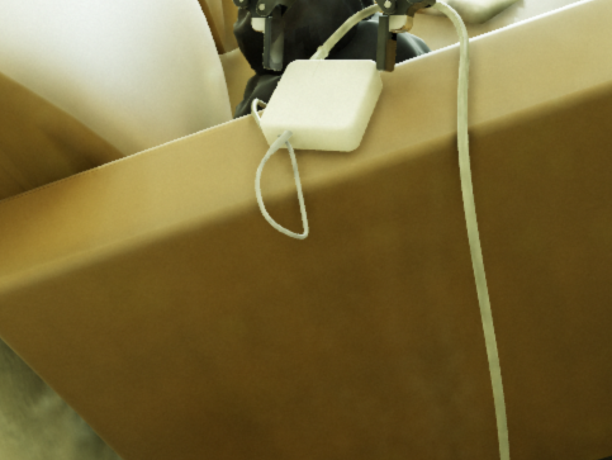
The camera is separated from the white power cable near <501, 431> by 0.555 m.
The direct distance between pixel <465, 114> and the white power cable near <501, 431> works out to 0.228 m.
The scene depth at the white power adapter near <322, 100> is 0.556 m.
